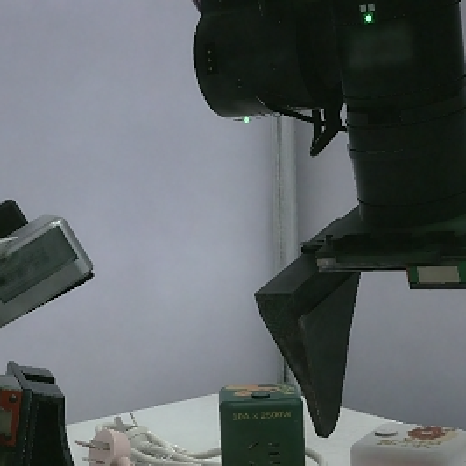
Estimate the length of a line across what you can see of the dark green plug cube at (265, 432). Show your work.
Physical span ≈ 5.7 cm
Edge pixels: (220, 435), (304, 431)
Span in the image = sqrt((304 - 220)^2 + (435 - 431)^2) = 84 px
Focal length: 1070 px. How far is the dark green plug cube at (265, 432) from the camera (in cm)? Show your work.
Depth = focal length * physical span / span in the image = 1070 * 5.7 / 84 = 72.6 cm
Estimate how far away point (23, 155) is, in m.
1.018
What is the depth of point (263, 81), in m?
0.496
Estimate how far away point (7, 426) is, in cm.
35.9
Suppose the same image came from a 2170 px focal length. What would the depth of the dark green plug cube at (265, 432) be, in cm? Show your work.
Depth = focal length * physical span / span in the image = 2170 * 5.7 / 84 = 147.2 cm
